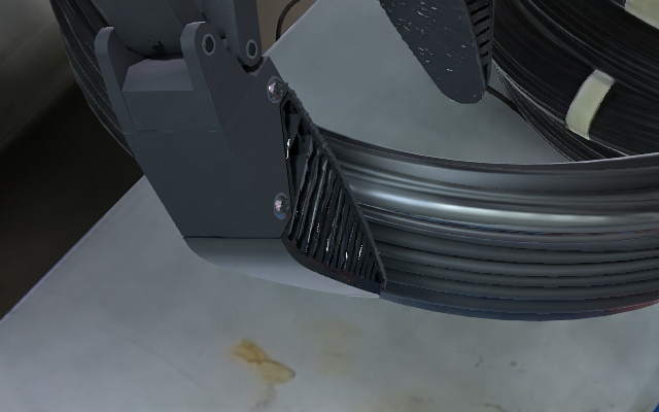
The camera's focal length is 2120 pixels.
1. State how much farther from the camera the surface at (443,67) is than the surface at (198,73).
4 inches
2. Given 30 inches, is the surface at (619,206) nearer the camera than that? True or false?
true
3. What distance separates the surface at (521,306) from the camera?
22 inches
